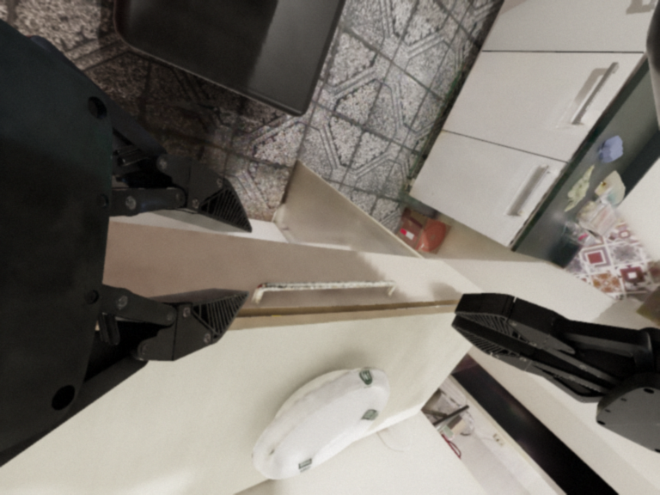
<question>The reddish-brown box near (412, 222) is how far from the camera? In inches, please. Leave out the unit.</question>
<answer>75</answer>
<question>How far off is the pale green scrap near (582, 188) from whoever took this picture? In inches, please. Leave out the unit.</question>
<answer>46</answer>
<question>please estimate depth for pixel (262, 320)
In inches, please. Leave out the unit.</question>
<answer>11</answer>
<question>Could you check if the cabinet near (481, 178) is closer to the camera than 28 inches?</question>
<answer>no</answer>
